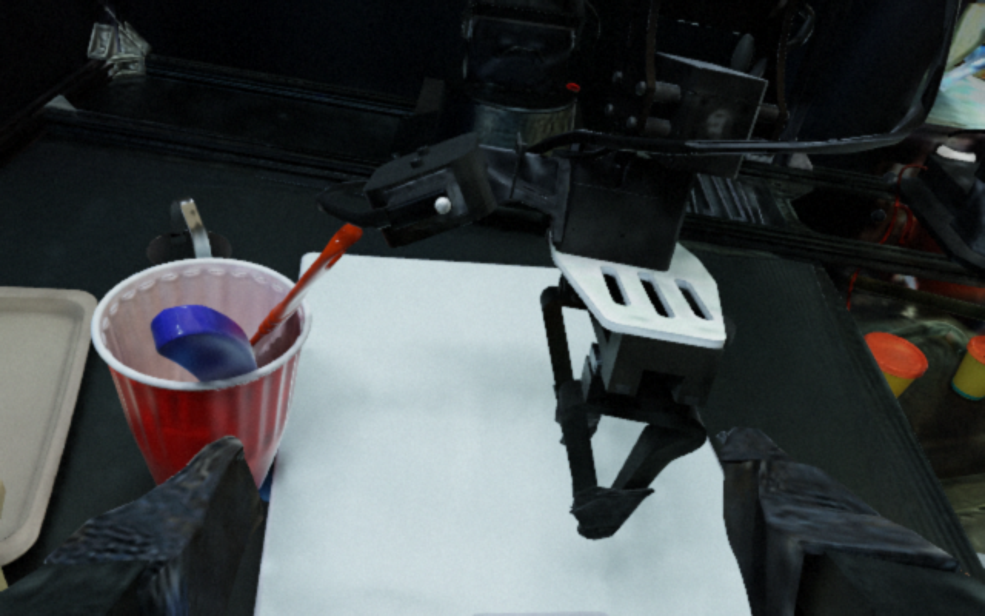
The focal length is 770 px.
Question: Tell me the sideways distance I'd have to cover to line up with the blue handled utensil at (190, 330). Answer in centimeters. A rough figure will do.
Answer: left 11 cm

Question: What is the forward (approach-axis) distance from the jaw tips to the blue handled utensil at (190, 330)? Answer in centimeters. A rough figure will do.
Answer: roughly 16 cm

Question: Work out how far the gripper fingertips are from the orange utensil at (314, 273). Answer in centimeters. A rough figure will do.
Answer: roughly 23 cm

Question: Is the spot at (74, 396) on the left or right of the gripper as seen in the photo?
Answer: left

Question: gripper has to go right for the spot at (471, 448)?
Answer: no

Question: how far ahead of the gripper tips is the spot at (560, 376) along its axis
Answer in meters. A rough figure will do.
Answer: roughly 0.22 m

